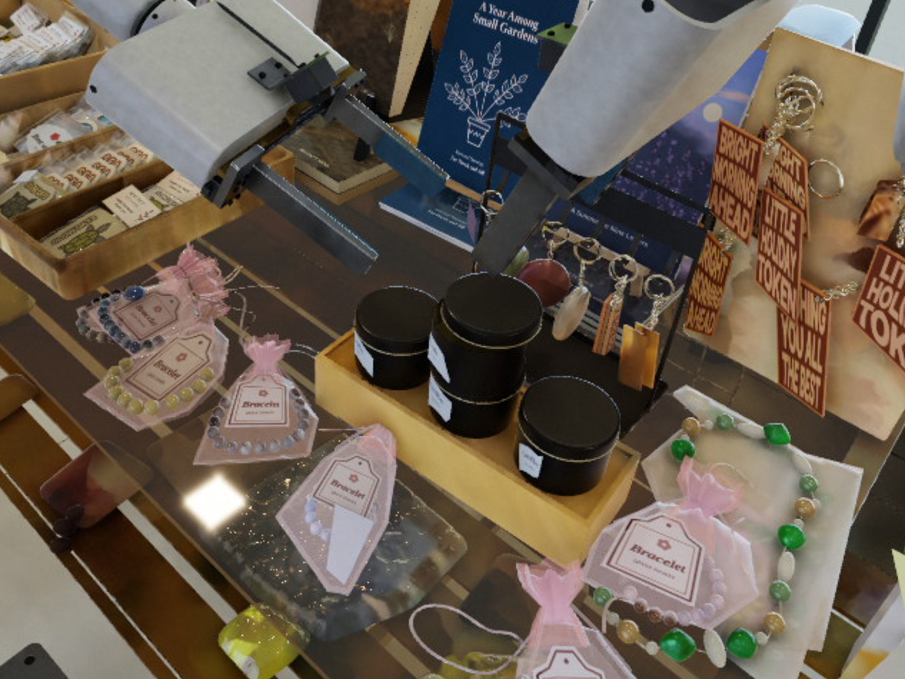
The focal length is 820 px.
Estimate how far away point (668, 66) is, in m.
0.313
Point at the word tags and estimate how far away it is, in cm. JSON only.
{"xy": [774, 213], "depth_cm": 62.1}
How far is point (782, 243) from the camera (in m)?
0.626
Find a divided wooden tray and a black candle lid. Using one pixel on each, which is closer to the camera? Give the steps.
Divided wooden tray: at (87, 265), depth ≈ 71.6 cm
Black candle lid: at (472, 309), depth ≈ 53.3 cm
Comparison: 53.3 < 71.6
Closer: black candle lid
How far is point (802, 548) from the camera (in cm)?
57.7
